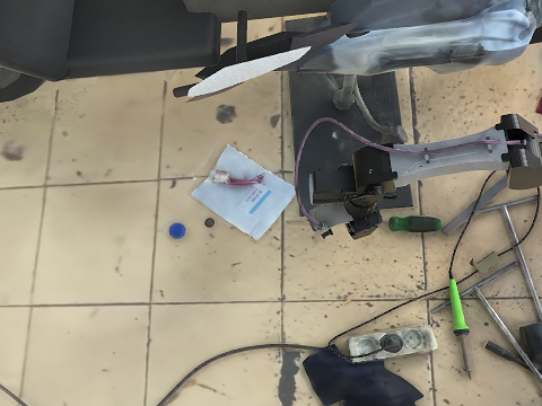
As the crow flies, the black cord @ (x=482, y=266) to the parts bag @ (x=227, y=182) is two feet.
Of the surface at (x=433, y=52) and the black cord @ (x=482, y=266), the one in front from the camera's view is the surface at (x=433, y=52).
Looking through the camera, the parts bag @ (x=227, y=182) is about five feet away.
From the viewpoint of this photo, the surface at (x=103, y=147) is five feet away.
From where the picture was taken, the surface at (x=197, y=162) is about five feet away.
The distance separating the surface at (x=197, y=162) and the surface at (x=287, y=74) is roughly one foot.
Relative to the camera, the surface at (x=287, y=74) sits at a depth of five feet.
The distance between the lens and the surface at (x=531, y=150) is three feet.
